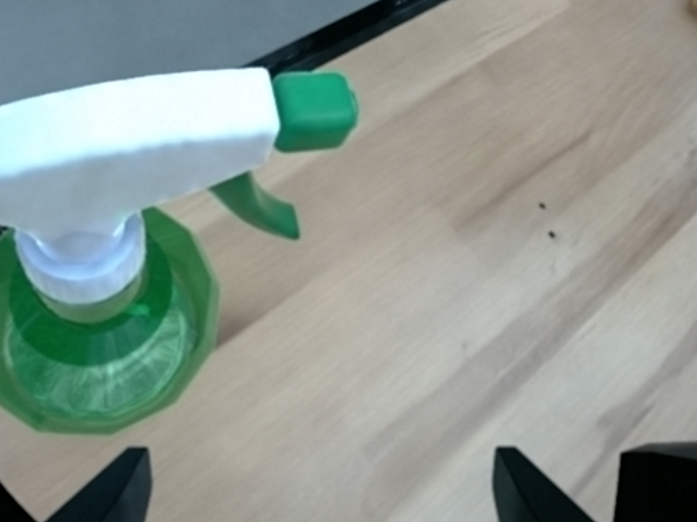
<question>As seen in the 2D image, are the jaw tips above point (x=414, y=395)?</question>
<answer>no</answer>
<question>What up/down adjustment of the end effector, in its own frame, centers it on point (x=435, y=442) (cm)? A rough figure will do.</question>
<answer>down 10 centimeters</answer>
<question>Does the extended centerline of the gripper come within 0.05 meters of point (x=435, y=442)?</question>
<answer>no</answer>
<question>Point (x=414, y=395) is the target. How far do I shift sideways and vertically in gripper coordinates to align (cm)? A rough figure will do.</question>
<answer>right 4 centimeters / down 9 centimeters</answer>
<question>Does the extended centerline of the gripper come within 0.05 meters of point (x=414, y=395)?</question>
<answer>no</answer>
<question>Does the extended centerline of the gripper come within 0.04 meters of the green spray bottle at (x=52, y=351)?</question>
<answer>no</answer>
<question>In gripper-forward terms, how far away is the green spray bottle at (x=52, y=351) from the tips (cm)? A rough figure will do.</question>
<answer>about 6 centimeters</answer>
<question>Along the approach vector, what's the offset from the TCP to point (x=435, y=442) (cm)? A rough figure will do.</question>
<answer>about 13 centimeters</answer>
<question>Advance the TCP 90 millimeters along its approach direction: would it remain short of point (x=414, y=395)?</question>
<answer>yes</answer>
